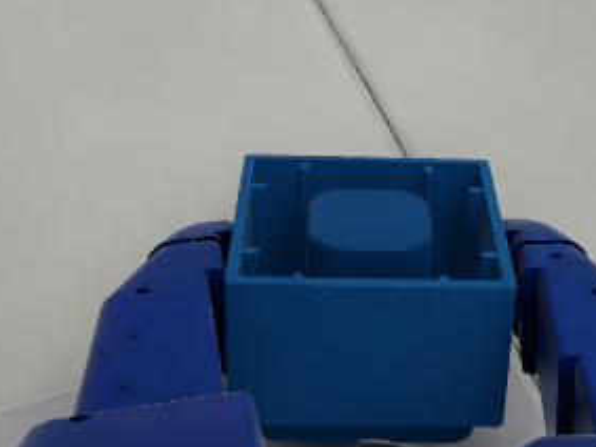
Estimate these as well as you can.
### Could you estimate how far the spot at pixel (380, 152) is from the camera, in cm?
about 21.1cm

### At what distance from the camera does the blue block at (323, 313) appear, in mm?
about 137mm

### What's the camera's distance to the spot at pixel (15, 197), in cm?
about 20.5cm

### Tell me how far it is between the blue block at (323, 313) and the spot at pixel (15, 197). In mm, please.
about 84mm

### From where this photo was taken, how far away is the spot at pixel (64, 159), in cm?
about 21.1cm

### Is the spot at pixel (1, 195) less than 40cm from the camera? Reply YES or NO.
YES

